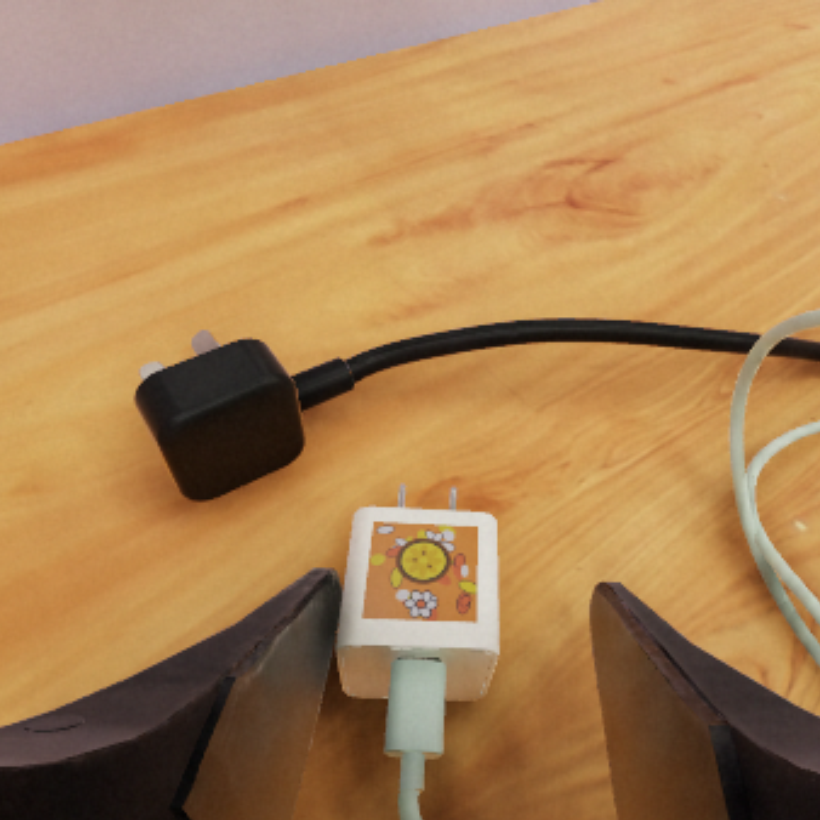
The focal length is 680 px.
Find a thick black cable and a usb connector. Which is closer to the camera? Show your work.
Thick black cable: at (428, 348), depth ~ 19.1 cm
Usb connector: at (425, 690), depth ~ 13.0 cm
Comparison: 13.0 < 19.1
Closer: usb connector
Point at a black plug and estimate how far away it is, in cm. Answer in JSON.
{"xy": [205, 399], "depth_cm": 15.7}
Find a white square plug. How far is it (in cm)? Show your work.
Pixel: (401, 551)
Endpoints: (344, 590), (496, 595)
Apparent span = sqrt((496 - 344)**2 + (595 - 590)**2) = 152 px
Actual span ~ 3.1 cm
Depth = focal length * actual span / apparent span = 680 * 3.1 / 152 = 13.9 cm
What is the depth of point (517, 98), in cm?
34.5
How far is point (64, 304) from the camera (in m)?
0.221
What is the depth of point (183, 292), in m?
0.230
